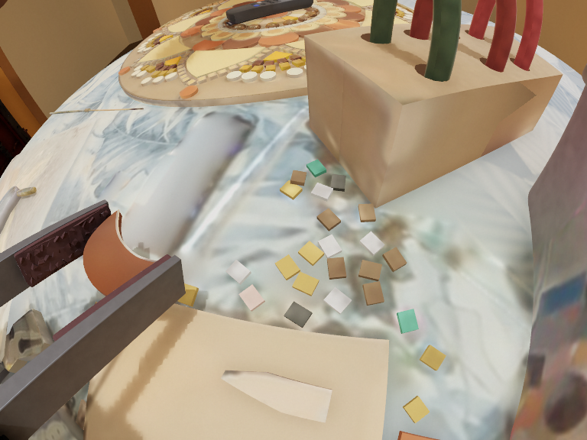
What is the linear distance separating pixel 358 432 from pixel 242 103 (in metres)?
0.246

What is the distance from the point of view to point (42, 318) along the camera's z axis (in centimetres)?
12.8

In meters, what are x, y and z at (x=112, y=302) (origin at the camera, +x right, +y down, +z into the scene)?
(-0.058, 0.026, 0.070)

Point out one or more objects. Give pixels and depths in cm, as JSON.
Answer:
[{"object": "white mosaic tile", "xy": [325, 244], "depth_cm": 14.2}, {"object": "pliers", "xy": [502, 15], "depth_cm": 8.6}, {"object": "peach tile shard", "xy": [280, 393], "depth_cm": 10.0}]

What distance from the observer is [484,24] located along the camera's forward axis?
129 mm

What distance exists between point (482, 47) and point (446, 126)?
0.307ft

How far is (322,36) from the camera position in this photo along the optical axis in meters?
0.130

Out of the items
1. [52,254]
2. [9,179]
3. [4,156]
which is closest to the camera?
[52,254]

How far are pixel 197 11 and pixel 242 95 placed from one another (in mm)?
418

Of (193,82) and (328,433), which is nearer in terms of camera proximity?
(328,433)

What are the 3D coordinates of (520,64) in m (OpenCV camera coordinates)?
(0.159, -0.108, 0.118)

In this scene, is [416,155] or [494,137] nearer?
[416,155]

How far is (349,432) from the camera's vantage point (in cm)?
9.1

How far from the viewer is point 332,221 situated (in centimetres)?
14.9

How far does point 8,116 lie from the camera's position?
328 mm

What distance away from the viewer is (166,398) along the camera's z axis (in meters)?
0.102

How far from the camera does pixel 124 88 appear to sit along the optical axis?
264 mm

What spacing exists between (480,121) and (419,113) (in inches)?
2.57
